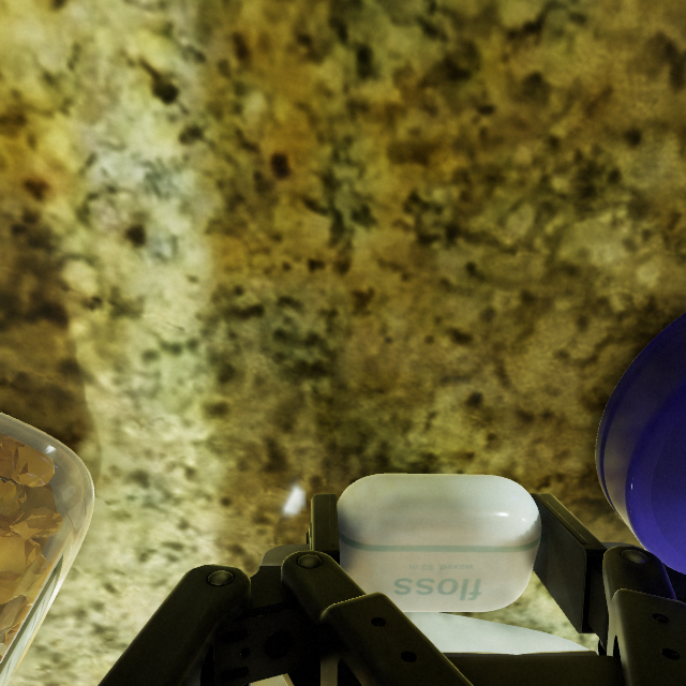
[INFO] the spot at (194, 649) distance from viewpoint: 3.5 inches.
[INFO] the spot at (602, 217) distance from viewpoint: 5.8 inches.
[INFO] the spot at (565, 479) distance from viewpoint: 7.4 inches.
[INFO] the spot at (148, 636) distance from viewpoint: 3.5 inches.
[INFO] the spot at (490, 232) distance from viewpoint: 5.8 inches.
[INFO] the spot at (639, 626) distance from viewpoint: 3.4 inches.
